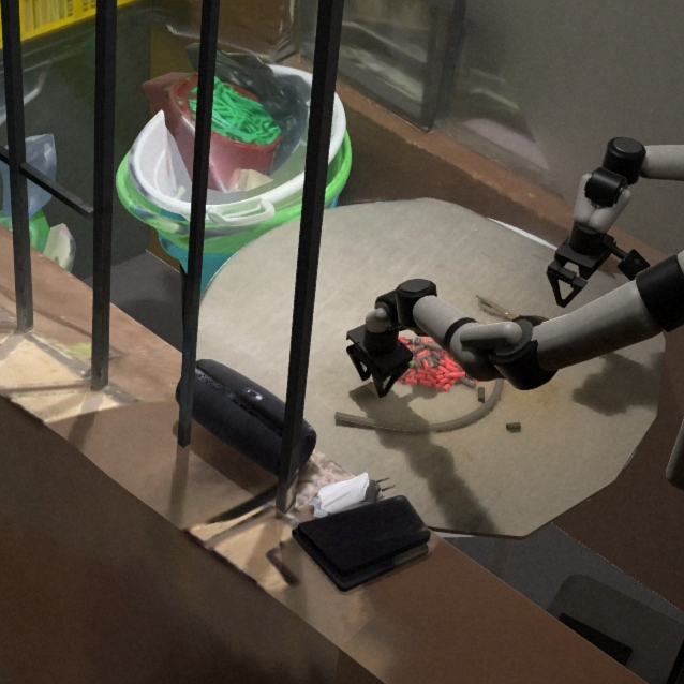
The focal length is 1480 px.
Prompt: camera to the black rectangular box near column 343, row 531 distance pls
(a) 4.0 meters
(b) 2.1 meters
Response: (b) 2.1 meters

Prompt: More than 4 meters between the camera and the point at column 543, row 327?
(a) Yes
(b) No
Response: (b) No

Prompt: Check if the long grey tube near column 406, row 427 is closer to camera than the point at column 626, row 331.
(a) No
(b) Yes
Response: (a) No

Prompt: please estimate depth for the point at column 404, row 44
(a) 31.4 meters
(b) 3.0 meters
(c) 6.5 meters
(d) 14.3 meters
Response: (b) 3.0 meters

